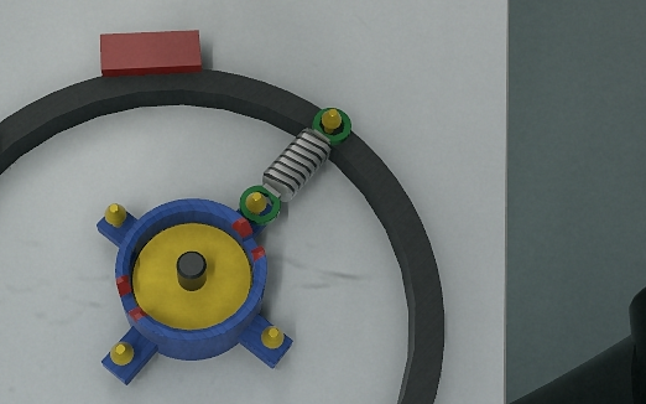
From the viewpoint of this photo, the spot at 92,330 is 357 mm away.
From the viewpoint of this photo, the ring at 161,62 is 391 mm away.
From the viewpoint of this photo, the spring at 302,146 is 379 mm away.
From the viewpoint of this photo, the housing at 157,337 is 332 mm away.
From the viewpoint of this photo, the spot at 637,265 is 1237 mm away.
